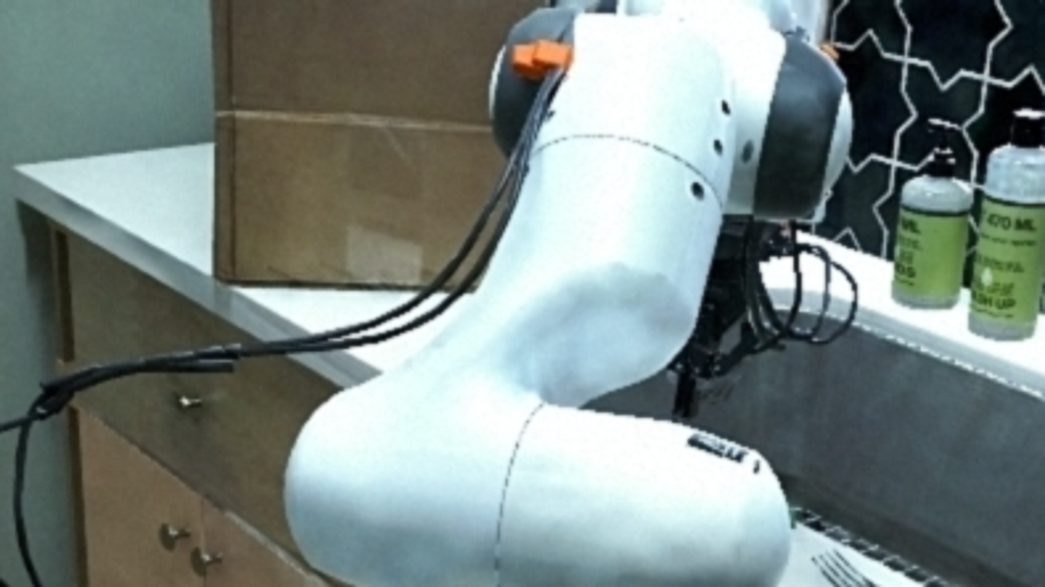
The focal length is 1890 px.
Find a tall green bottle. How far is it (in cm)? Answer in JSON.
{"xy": [1033, 202], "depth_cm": 171.3}
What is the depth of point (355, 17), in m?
1.732
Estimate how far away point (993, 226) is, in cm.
173.4
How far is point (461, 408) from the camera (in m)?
0.918
